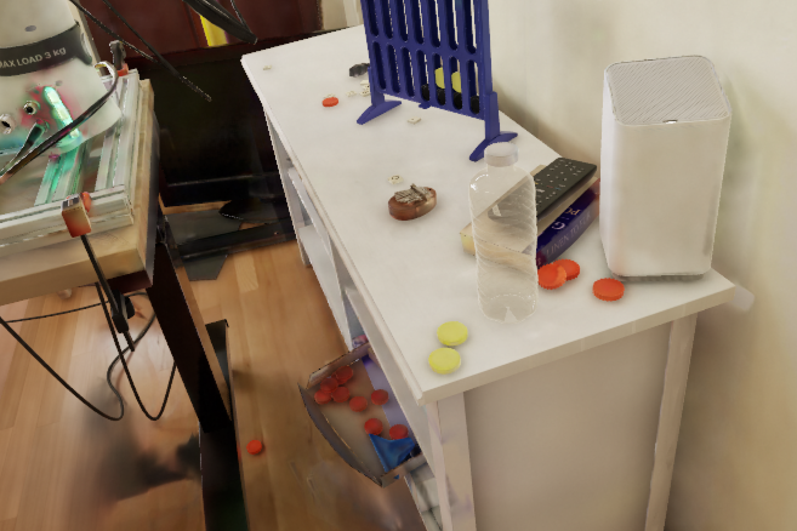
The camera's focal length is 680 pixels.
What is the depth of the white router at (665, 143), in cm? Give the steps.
True size ~ 23.4 cm
Opposite edges: (661, 280), (669, 57)
Size in pixels = sqrt((669 - 661)**2 + (280 - 57)**2) = 223 px
Depth = focal length * true size / size in pixels = 680 * 23.4 / 223 = 71.4 cm
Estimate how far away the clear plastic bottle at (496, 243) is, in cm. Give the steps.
True size ~ 6.0 cm
Opposite edges: (474, 245), (535, 241)
Size in pixels = sqrt((535 - 474)**2 + (245 - 241)**2) = 61 px
Depth = focal length * true size / size in pixels = 680 * 6.0 / 61 = 66.9 cm
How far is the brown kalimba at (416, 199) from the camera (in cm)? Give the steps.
True size ~ 7.2 cm
Opposite edges: (389, 213), (435, 190)
Size in pixels = sqrt((435 - 389)**2 + (213 - 190)**2) = 51 px
Depth = focal length * true size / size in pixels = 680 * 7.2 / 51 = 96.0 cm
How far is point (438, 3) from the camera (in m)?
0.991
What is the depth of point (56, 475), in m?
1.470
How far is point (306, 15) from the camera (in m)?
2.588
